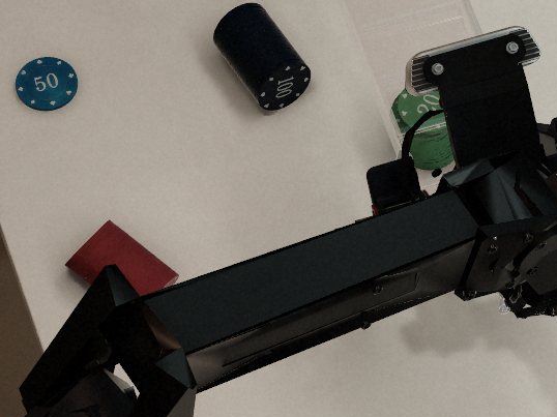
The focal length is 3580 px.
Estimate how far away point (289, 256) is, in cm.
184.2
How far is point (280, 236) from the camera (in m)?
2.21
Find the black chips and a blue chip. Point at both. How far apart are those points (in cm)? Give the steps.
Black chips: at (279, 73), depth ≈ 222.1 cm
Blue chip: at (49, 93), depth ≈ 224.2 cm
Offset across the image ≈ 14.7 cm
Depth offset = 224.2 - 222.1 = 2.1 cm
Distance = sqrt(offset across the image^2 + depth offset^2) = sqrt(14.7^2 + 2.1^2) = 14.8 cm
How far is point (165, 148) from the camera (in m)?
2.23
